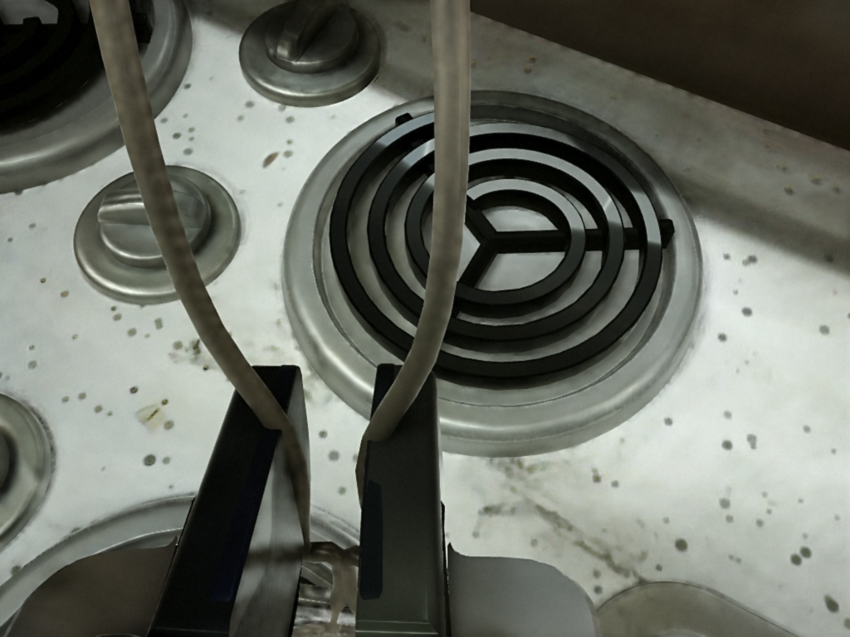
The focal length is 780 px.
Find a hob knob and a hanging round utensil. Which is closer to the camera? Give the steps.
Hob knob: pixel (316, 26), depth ≈ 28.5 cm
Hanging round utensil: pixel (136, 126), depth ≈ 5.6 cm
Compare the depths: 5.6 < 28.5
Closer to the camera: hanging round utensil
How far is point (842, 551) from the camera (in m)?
0.21
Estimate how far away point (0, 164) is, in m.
0.26
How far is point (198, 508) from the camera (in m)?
0.07
